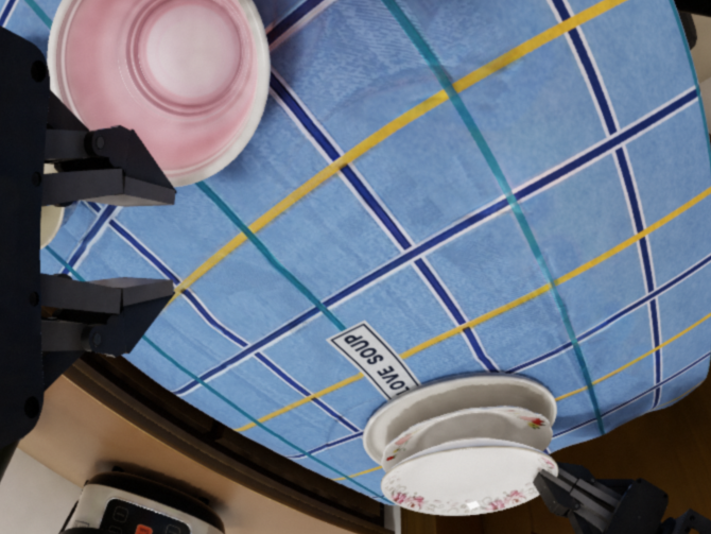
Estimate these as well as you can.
Measured along the approach axis, the fingertips are short of the white round dish at (x=483, y=467) by 216 mm.
The gripper is lined up with the white round dish at (x=483, y=467) once it moves 208 mm to the right and 227 mm down.
Measured along the approach axis, the fingertips are short of pixel (x=501, y=231) by 112 mm.
Pixel (x=501, y=231) lies to the gripper's right.
Aligning the TCP with pixel (x=333, y=78) requires a shift to the right.
Pixel (x=333, y=78) sits 201 mm from the camera.
